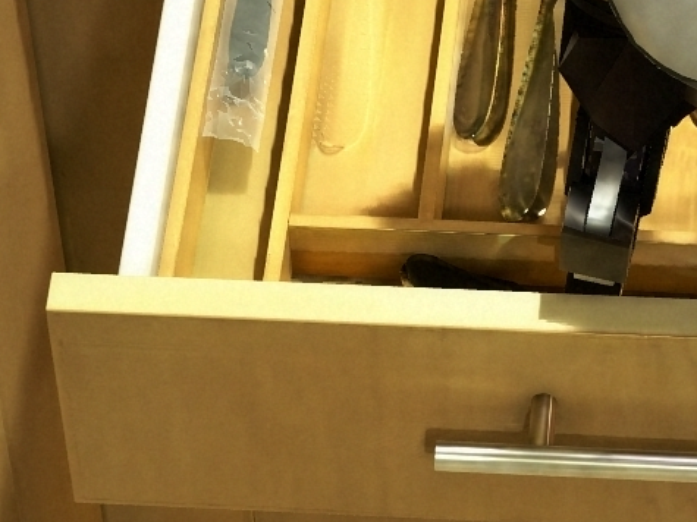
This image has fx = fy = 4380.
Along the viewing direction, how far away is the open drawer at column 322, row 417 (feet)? 5.6
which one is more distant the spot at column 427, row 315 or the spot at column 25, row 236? spot at column 25, row 236
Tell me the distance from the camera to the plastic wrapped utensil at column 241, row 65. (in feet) 6.0
